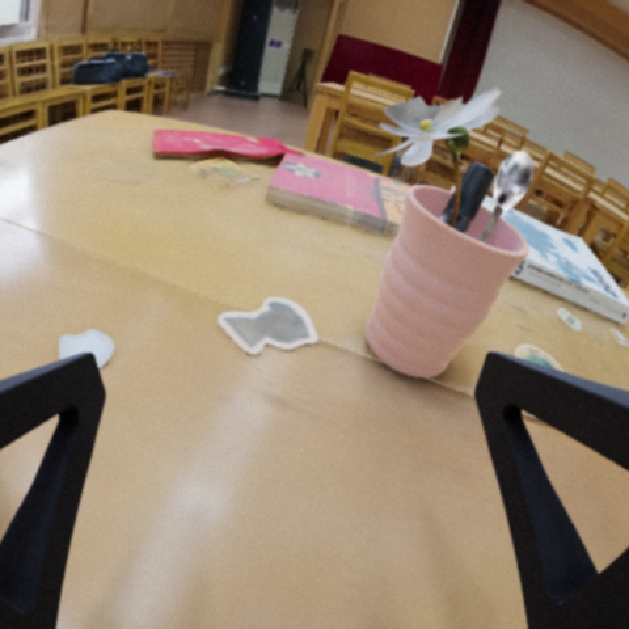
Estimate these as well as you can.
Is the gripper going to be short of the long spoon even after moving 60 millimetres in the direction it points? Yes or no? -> Yes.
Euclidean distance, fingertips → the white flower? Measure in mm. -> 123 millimetres.
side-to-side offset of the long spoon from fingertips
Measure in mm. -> 142 millimetres to the right.
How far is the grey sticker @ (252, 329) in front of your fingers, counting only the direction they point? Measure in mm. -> 135 millimetres.
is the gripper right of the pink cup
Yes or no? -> No.
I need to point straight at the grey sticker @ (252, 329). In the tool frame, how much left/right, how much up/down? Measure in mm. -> 21 millimetres to the left, then 65 millimetres down.
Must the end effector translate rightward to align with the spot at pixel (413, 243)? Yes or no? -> Yes.
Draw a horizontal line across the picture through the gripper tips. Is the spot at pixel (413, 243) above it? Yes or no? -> Yes.
